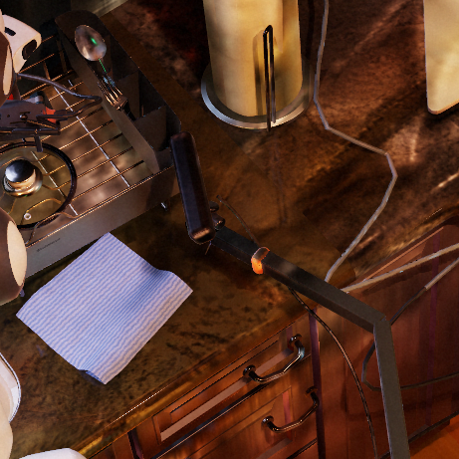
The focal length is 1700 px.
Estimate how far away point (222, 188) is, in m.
2.49
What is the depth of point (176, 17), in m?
2.70
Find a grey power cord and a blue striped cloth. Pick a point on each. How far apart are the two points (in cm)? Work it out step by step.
Grey power cord: pixel (324, 35), depth ≈ 252.5 cm
Blue striped cloth: pixel (84, 325), depth ≈ 238.2 cm
Gap across the image ≈ 54.8 cm
Depth gap = 252.5 - 238.2 = 14.3 cm
Straight-line distance = sqrt(gap across the image^2 + depth gap^2) = sqrt(54.8^2 + 14.3^2) = 56.6 cm
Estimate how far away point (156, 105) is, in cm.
243.1
